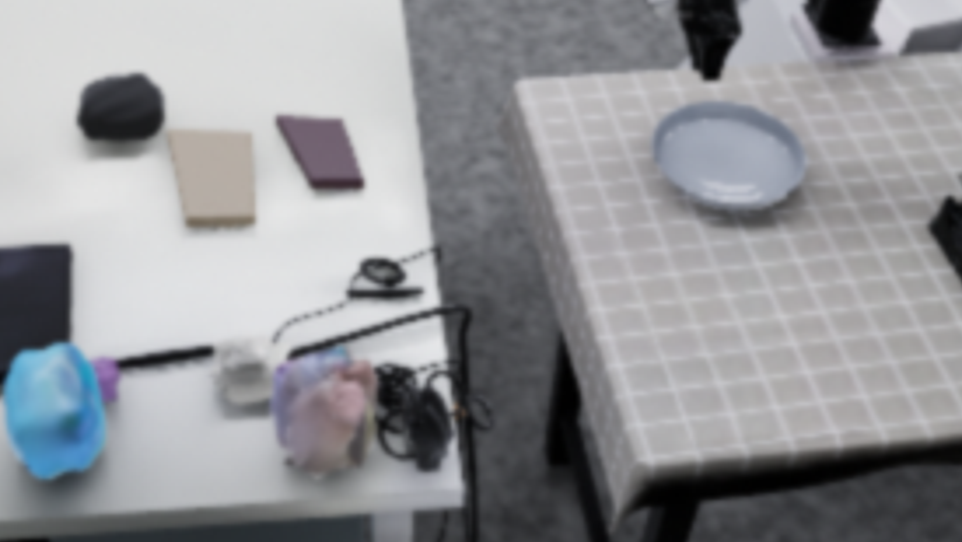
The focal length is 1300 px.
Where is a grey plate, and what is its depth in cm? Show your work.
Position in the image: (683, 141)
Edges: (655, 155), (803, 155)
Span in the image = 803 − 655 = 148 px
True span ≈ 17.9 cm
Distance = focal length × true span ÷ span in the image = 1300 × 17.9 ÷ 148 = 157.2 cm
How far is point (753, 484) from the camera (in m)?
1.306
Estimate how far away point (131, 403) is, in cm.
128.3
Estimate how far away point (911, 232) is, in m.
1.492
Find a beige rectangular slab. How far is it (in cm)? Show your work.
Position in the image: (215, 190)
Edges: (174, 178), (255, 178)
Span in the image = 255 − 174 = 81 px
True span ≈ 9.1 cm
Distance = focal length × true span ÷ span in the image = 1300 × 9.1 ÷ 81 = 146.0 cm
